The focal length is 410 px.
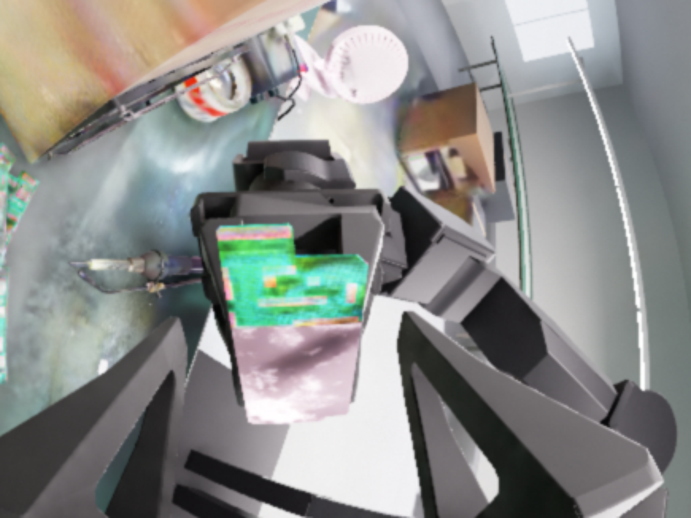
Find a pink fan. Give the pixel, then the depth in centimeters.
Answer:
[375, 65], 54.3 centimeters

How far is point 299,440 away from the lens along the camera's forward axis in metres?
1.60

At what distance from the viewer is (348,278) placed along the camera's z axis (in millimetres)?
112

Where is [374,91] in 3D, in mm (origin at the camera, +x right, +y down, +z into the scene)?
(48, -254, 583)

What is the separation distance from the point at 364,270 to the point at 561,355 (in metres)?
0.43

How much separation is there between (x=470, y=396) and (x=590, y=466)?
2.8 centimetres

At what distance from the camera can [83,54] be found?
0.16 metres

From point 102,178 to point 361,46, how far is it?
1.286ft

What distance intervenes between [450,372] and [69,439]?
2.80 inches

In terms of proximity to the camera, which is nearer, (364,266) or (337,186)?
(364,266)

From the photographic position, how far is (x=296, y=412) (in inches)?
5.85

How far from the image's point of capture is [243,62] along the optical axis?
0.41 meters

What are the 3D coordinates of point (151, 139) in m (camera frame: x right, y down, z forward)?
(-0.192, -0.118, 0.358)

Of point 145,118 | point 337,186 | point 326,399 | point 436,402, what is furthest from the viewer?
point 145,118

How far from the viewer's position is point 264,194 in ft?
0.65

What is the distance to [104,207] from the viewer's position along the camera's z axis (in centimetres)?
31.2

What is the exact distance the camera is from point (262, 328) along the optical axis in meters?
0.12

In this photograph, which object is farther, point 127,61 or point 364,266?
point 127,61
